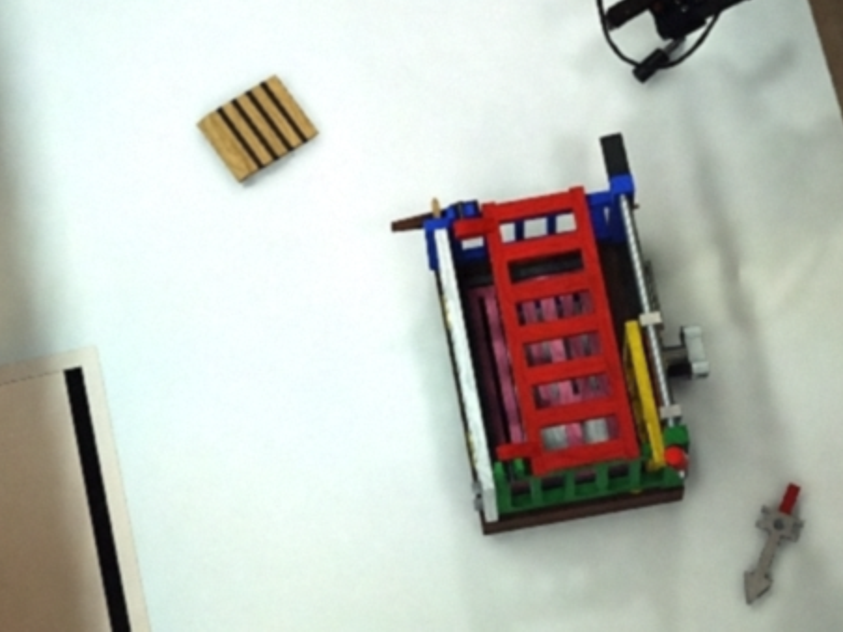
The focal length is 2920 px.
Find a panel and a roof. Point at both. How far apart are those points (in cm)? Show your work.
Panel: at (631, 351), depth ≈ 191.0 cm
Roof: at (580, 411), depth ≈ 189.0 cm
Gap across the image ≈ 5.1 cm
Depth gap = 191.0 - 189.0 = 2.0 cm
Distance = √(gap across the image² + depth gap²) = √(5.1² + 2.0²) = 5.5 cm
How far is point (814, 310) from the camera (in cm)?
203.1
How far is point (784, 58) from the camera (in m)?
2.10
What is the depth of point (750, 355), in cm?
202.2
